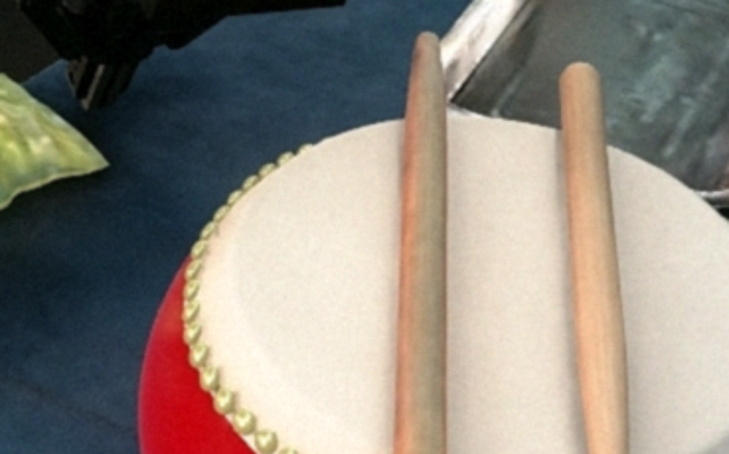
Tell me which of the spot at (275, 172) and the spot at (162, 245) is more distant from the lens.
spot at (162, 245)

the spot at (91, 346) further than 200 cm from cam
Answer yes or no.
No.

Going by depth from the camera, is the spot at (641, 354) the nearer one relative to the spot at (99, 2)? Answer yes or no.
Yes.

So how far away from us is the spot at (629, 409) in this picture in cm? Round it. Number only.
53

Find the real distance, not the image one, between the spot at (162, 245) and the spot at (629, 409). Answer in cm. Round it. Number only.
29

For this image, determine the depth of the spot at (427, 395). Answer in cm. Round it. Number only.
50

Estimate the real-world distance between the spot at (427, 395) and the spot at (275, 172). Answer in cm. Round it. Number only.
13

